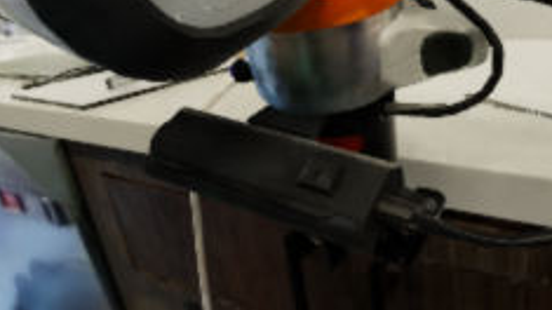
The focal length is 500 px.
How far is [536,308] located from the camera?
365 millimetres

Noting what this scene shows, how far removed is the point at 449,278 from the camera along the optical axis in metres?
0.410

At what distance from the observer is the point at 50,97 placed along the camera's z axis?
2.511 feet

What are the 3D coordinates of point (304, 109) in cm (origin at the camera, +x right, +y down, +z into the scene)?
(1.7, -2.3, 26.5)

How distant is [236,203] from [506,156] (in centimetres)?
23.2

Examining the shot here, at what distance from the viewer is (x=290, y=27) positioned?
235 mm

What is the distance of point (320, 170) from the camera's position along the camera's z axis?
219 millimetres

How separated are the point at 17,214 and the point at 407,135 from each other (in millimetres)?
761

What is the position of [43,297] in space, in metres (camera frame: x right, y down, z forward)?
(-0.438, 0.282, 1.044)

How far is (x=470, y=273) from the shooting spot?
1.295ft

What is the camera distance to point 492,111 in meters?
0.476

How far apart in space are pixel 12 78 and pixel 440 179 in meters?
0.841

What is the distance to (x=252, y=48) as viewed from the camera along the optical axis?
0.865 feet

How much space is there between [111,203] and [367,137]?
55.4cm
